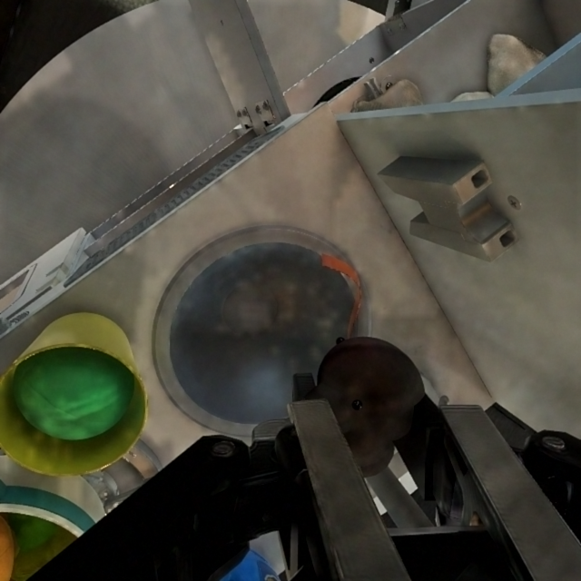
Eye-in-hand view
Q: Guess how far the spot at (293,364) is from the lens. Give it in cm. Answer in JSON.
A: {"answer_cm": 44.0}
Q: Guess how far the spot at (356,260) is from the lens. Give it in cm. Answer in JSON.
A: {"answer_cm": 38.4}
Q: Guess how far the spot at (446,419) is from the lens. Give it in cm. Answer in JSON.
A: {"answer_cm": 11.6}
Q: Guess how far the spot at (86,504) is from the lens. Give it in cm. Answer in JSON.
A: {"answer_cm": 31.5}
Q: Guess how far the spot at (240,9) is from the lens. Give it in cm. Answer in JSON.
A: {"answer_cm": 40.0}
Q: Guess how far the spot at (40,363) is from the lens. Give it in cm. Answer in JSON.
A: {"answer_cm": 26.7}
